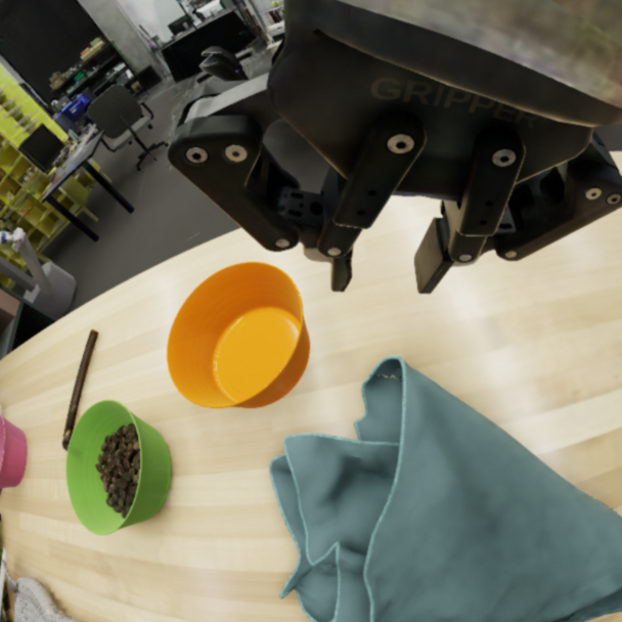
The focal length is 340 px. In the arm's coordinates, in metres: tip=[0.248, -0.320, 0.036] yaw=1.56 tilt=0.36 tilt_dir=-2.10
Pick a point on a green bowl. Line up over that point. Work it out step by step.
Green bowl: pixel (90, 509)
Going straight down, the gripper lands at: (400, 346)
Offset right in the picture ≈ -0.280 m
Offset up in the picture ≈ -0.136 m
Picture right, in the arm's axes = (cos(yaw), sin(yaw)) = (cos(1.56), sin(1.56)) = (0.011, 1.000)
Picture up, in the arm's axes = (-sin(yaw), cos(yaw)) = (-1.000, 0.011)
Move = offset right × picture right + offset up × picture up = -0.280 × (0.011, 1.000) + (-0.136) × (-1.000, 0.011) = (0.133, -0.281) m
Goal = tip + move = (0.248, -0.320) + (0.133, -0.281) = (0.381, -0.601) m
Length of the move = √(0.133² + (-0.281)²) = 0.311 m
Lined up already (within 0.02 m)? 0.311 ≥ 0.02, so no
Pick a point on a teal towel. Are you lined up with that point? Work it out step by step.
Teal towel: pixel (425, 564)
Going straight down, the gripper lands at: (400, 346)
Offset right in the picture ≈ 0.009 m
Offset up in the picture ≈ -0.143 m
Picture right, in the arm's axes = (cos(yaw), sin(yaw)) = (cos(1.56), sin(1.56)) = (0.011, 1.000)
Picture up, in the arm's axes = (-sin(yaw), cos(yaw)) = (-1.000, 0.011)
Move = offset right × picture right + offset up × picture up = 0.009 × (0.011, 1.000) + (-0.143) × (-1.000, 0.011) = (0.143, 0.007) m
Goal = tip + move = (0.248, -0.320) + (0.143, 0.007) = (0.391, -0.313) m
Length of the move = √(0.143² + 0.007²) = 0.143 m
Lined up (within 0.02 m)? 0.143 ≥ 0.02, so no
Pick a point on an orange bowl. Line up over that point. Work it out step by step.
Orange bowl: pixel (258, 314)
Going straight down, the gripper lands at: (400, 346)
Offset right in the picture ≈ -0.120 m
Offset up in the picture ≈ 0.049 m
Picture right, in the arm's axes = (cos(yaw), sin(yaw)) = (cos(1.56), sin(1.56)) = (0.011, 1.000)
Picture up, in the arm's axes = (-sin(yaw), cos(yaw)) = (-1.000, 0.011)
Move = offset right × picture right + offset up × picture up = -0.120 × (0.011, 1.000) + 0.049 × (-1.000, 0.011) = (-0.050, -0.119) m
Goal = tip + move = (0.248, -0.320) + (-0.050, -0.119) = (0.198, -0.439) m
Length of the move = √((-0.050)² + (-0.119)²) = 0.129 m
Lined up already (within 0.02 m)? 0.129 ≥ 0.02, so no
